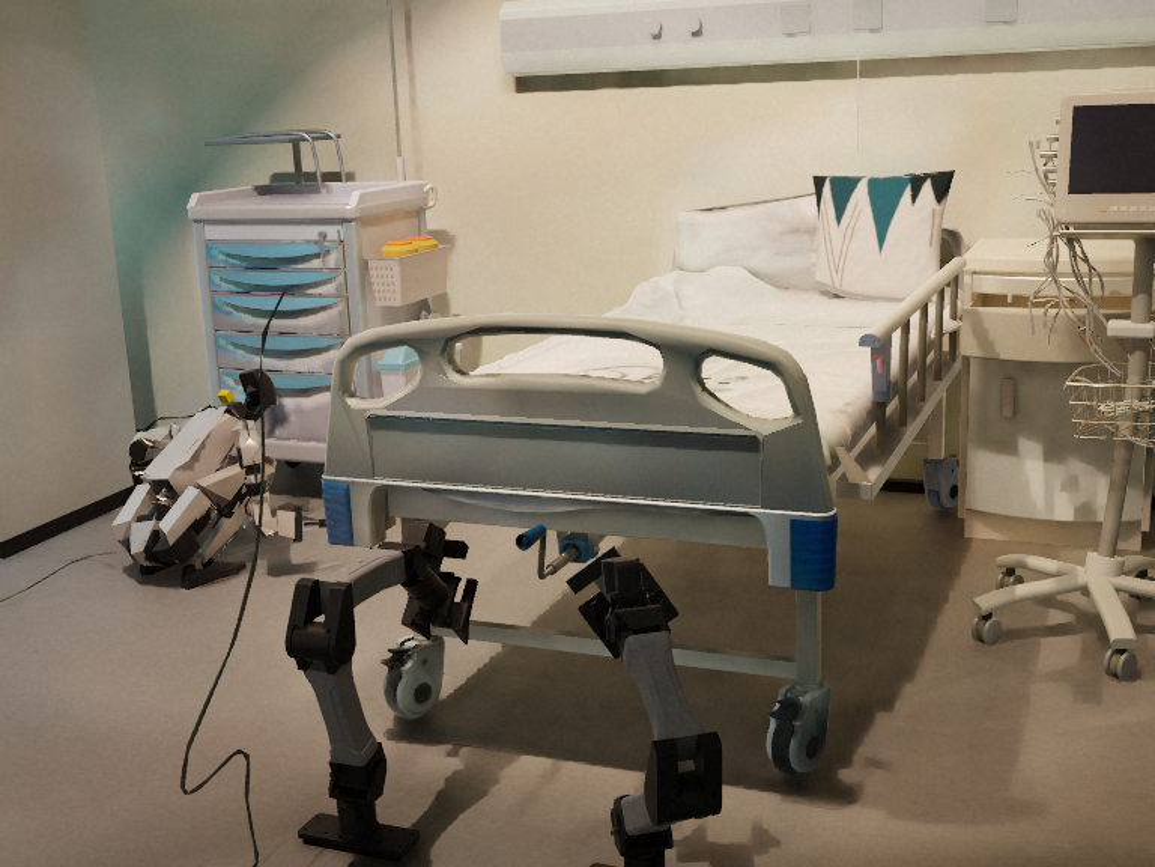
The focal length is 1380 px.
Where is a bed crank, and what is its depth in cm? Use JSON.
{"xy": [567, 556], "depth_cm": 235.6}
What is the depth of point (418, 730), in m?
2.687
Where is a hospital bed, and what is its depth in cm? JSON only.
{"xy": [578, 444], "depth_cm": 229.2}
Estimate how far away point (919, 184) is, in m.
3.646
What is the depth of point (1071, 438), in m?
3.459
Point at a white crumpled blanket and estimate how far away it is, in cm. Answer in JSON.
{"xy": [715, 289], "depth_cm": 365.3}
